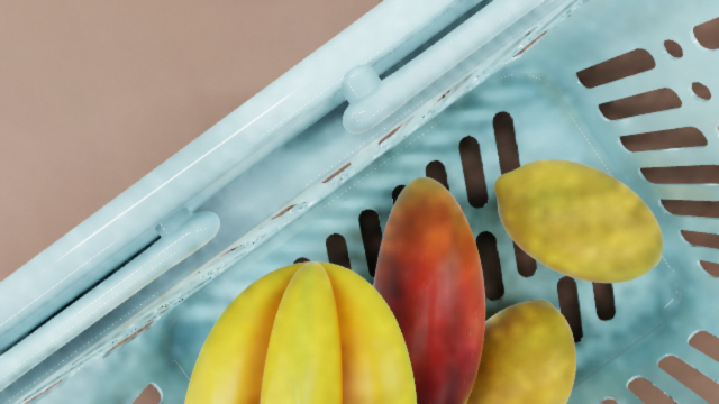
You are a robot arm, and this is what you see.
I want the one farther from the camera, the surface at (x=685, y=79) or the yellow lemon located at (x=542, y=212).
the yellow lemon located at (x=542, y=212)
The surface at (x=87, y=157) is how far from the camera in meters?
0.273 m
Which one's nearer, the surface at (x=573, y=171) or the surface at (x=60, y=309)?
the surface at (x=60, y=309)
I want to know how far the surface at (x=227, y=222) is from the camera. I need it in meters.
0.110 m
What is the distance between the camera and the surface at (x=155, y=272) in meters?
0.097 m
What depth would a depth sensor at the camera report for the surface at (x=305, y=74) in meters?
0.092 m
